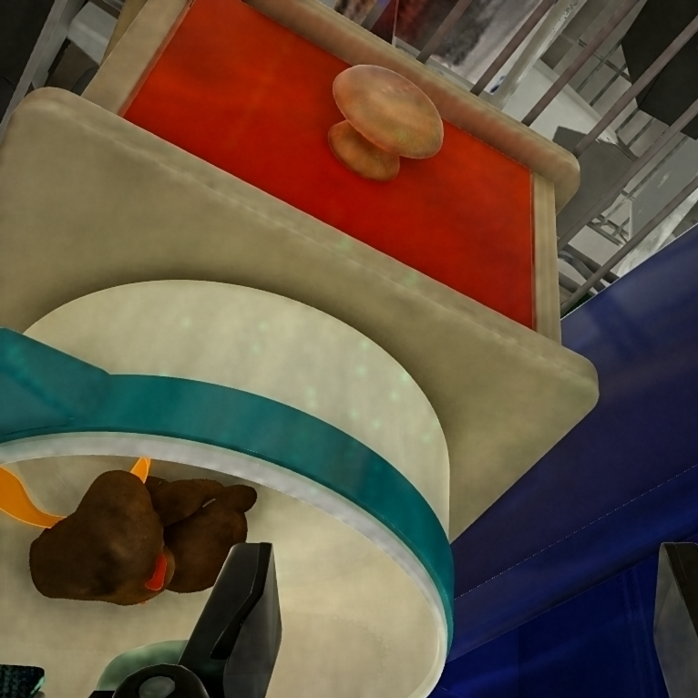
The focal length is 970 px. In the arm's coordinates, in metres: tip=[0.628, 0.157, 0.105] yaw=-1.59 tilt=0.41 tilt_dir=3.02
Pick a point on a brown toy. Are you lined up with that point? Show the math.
Brown toy: at (187, 532)
Where the gripper would land: (477, 328)
Offset right in the image ≈ -0.076 m
Offset up in the image ≈ -0.057 m
Image right, in the arm's axes = (cos(yaw), sin(yaw)) = (cos(-1.59), sin(-1.59)) = (-0.019, -1.000)
Image up, in the arm's axes = (-sin(yaw), cos(yaw)) = (1.000, -0.019)
Move = offset right · image right + offset up · image up = -0.076 · (-0.019, -1.000) + (-0.057) · (1.000, -0.019) = (-0.056, 0.077) m
Target = tip + move = (0.628, 0.157) + (-0.056, 0.077) = (0.572, 0.234) m
Length of the move = √((-0.056)² + 0.077²) = 0.095 m
Lined up (within 0.02 m)? 0.095 ≥ 0.02, so no
